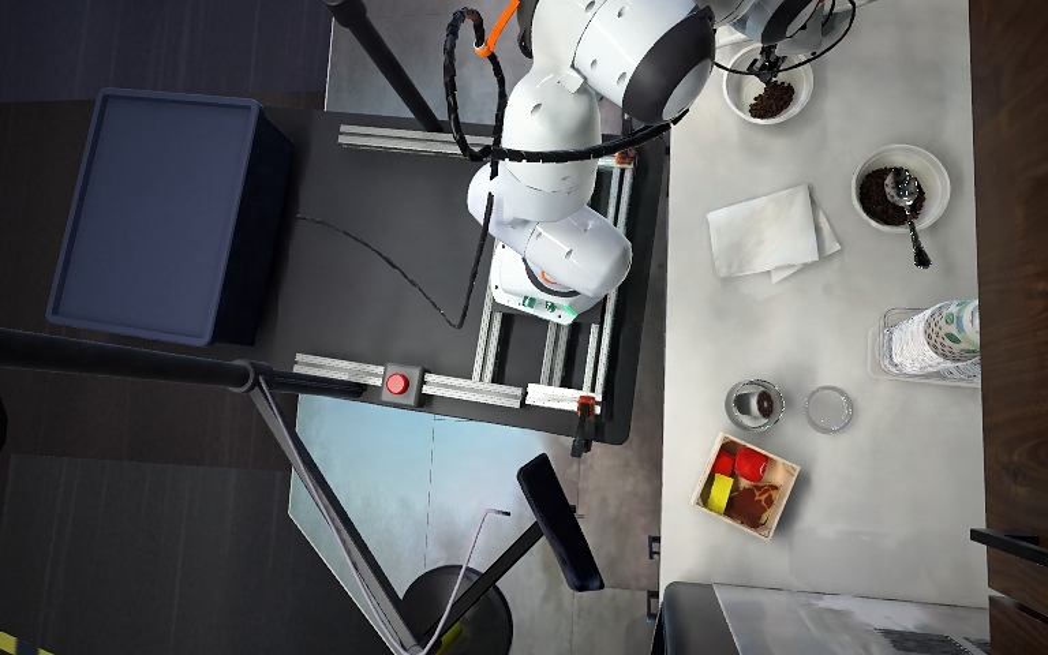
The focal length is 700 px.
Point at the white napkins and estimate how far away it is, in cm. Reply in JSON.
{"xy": [774, 224], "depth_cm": 124.7}
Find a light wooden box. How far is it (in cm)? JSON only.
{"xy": [790, 471], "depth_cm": 114.3}
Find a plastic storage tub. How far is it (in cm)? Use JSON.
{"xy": [179, 176], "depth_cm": 135.0}
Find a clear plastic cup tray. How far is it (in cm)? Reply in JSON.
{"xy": [875, 350], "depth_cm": 115.6}
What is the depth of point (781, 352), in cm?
123.0
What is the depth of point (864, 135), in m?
1.256
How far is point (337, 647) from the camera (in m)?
2.159
